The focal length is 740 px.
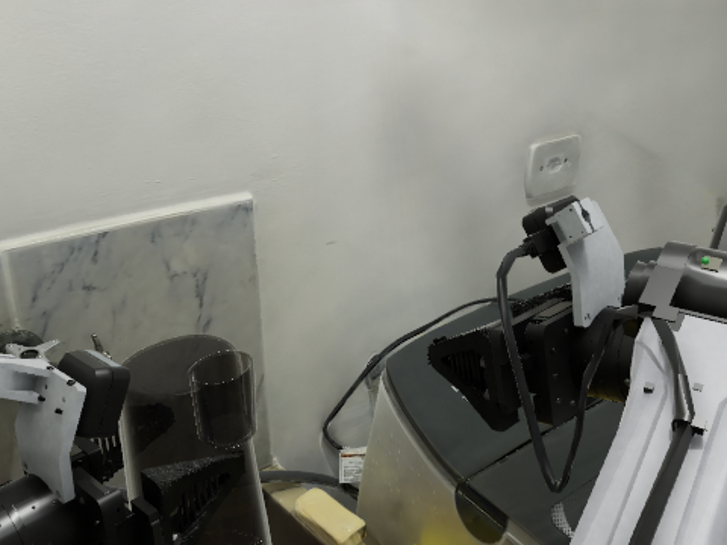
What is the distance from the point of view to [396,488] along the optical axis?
81.7cm

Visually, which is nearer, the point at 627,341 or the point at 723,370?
the point at 723,370

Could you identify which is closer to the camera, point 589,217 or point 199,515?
point 589,217

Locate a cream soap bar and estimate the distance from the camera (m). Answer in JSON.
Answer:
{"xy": [349, 524], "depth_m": 0.820}

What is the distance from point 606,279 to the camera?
1.476 feet

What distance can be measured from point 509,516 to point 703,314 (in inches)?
16.61

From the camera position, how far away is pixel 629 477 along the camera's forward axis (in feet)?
0.849

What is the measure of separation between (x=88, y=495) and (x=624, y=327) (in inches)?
11.85

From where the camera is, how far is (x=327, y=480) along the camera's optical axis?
92.1 cm

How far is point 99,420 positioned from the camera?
16.24 inches

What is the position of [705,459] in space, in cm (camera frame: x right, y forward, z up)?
(12.2, 25.7, -6.7)

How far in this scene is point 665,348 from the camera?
0.292 metres

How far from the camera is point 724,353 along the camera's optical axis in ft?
0.947

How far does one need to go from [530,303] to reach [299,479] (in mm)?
465

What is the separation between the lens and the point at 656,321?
1.011 feet

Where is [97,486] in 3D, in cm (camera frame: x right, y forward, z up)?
(-14.9, 42.4, -12.1)

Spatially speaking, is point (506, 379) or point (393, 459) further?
point (393, 459)

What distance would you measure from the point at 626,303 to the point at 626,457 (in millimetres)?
106
